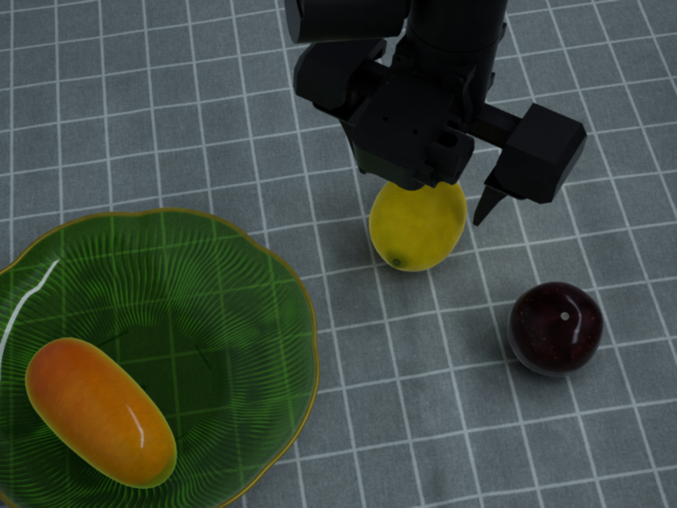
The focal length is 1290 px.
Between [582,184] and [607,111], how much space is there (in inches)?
3.06

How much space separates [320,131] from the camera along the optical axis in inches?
39.76

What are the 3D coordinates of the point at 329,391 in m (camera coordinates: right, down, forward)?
(-0.006, 0.094, 0.877)

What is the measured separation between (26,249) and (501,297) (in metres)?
0.335

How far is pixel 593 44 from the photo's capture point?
1.054 meters

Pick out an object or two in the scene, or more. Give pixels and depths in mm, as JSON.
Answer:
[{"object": "dark purple fruit", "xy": [557, 344], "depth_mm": 836}, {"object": "orange mango", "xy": [63, 389], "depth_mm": 802}]

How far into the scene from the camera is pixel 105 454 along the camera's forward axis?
2.590ft

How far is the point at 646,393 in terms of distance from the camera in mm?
868

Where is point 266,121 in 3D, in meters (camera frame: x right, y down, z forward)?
(-0.057, -0.104, 1.017)

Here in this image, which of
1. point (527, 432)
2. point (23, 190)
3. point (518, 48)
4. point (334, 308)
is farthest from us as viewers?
point (518, 48)

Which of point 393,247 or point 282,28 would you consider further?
point 282,28

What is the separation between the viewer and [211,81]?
1.044 meters

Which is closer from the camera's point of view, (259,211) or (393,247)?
(393,247)

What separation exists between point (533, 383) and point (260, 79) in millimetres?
345

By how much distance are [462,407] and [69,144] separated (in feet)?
1.241

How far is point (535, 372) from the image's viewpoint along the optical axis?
0.879 metres

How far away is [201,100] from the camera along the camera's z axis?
3.389ft

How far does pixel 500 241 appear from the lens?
0.942m
